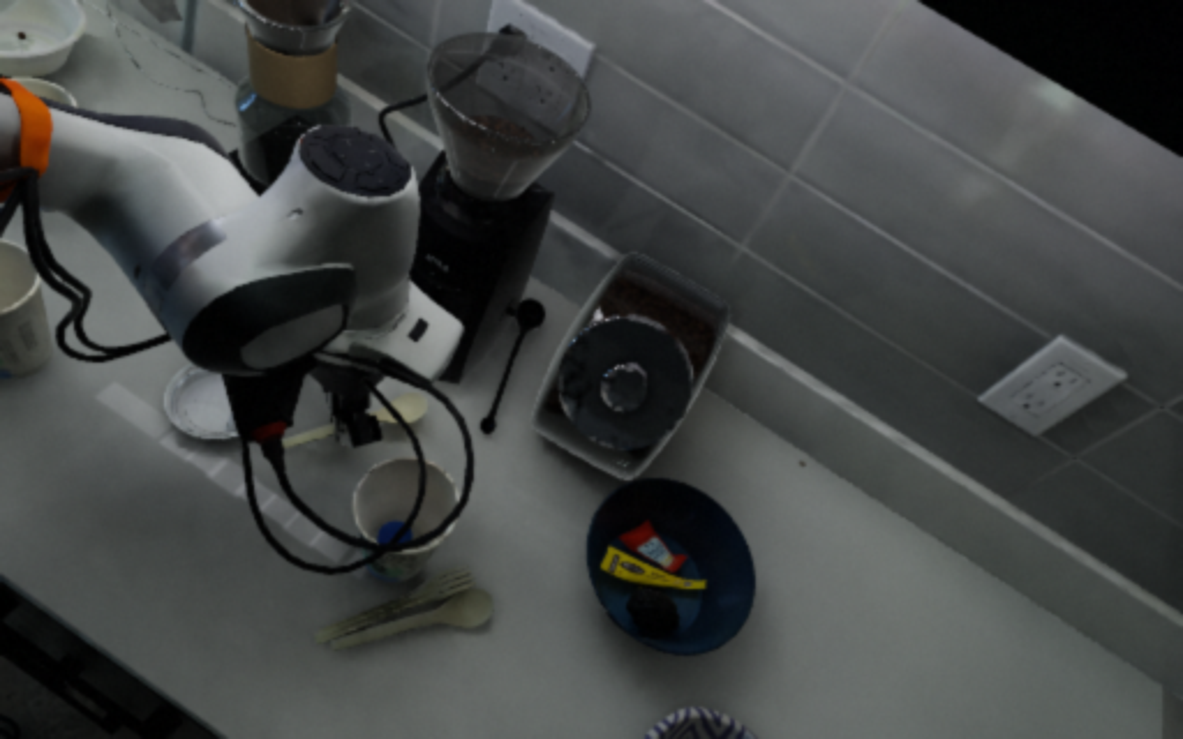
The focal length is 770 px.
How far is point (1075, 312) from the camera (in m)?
0.687
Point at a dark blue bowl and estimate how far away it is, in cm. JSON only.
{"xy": [655, 499], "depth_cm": 79.9}
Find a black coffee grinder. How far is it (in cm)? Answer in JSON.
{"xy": [497, 199], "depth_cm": 69.4}
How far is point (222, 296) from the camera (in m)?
0.442
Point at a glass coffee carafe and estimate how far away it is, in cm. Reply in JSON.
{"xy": [306, 72], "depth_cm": 79.4}
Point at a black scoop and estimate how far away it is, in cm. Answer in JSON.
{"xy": [530, 310], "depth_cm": 93.7}
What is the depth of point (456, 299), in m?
0.753
